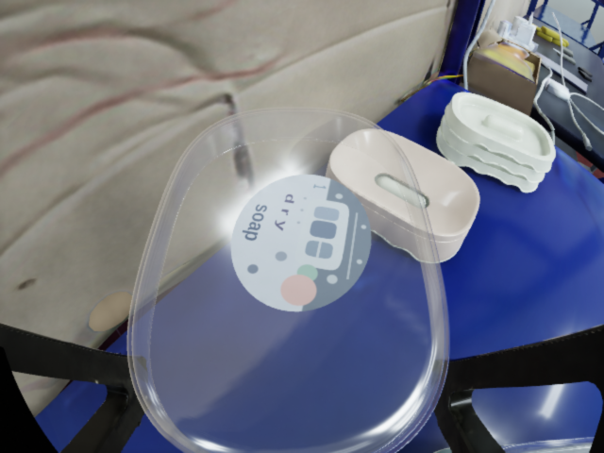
Can you see whether the spot at (536, 238) or the spot at (547, 328) is farther from the camera?
[A] the spot at (536, 238)
[B] the spot at (547, 328)
=> A
what depth is the wavy-edged oval trays at (494, 134) at
[A] 16 cm
[B] 28 cm
[C] 9 cm
=> B
Please determine whether the spot at (60, 130) is closer to the camera than the spot at (497, 177).
[A] Yes
[B] No
=> A
